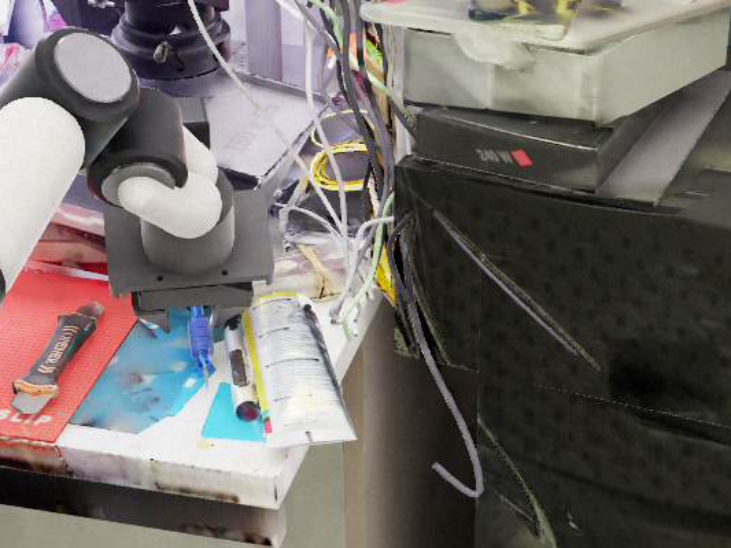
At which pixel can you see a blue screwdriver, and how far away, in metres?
(200, 332), 1.316 metres

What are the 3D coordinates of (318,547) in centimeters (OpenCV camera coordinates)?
(-5.0, 29.5, 213.6)

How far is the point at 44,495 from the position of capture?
1267mm

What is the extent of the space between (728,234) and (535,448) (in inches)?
9.12

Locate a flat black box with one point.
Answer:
(539,150)

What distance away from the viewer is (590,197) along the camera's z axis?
49.83 inches

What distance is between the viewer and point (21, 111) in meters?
1.047

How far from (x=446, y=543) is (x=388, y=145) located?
609mm

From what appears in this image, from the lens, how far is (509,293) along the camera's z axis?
1.299 m

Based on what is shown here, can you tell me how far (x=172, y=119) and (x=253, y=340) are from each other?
0.199 m

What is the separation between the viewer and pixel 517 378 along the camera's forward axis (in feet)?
4.432

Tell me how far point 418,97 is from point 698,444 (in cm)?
30.4

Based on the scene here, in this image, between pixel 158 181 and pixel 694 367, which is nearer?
pixel 158 181

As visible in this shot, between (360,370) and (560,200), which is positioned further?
(360,370)

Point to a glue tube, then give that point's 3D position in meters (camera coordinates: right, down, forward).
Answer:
[292, 381], at (-0.045, 0.067, 1.239)

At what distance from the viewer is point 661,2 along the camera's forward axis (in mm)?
1287

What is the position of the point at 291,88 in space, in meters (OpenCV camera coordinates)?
(-0.056, -0.140, 1.495)

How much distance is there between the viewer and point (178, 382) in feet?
4.238

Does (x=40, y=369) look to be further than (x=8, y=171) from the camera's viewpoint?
Yes

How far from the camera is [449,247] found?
1.322 meters
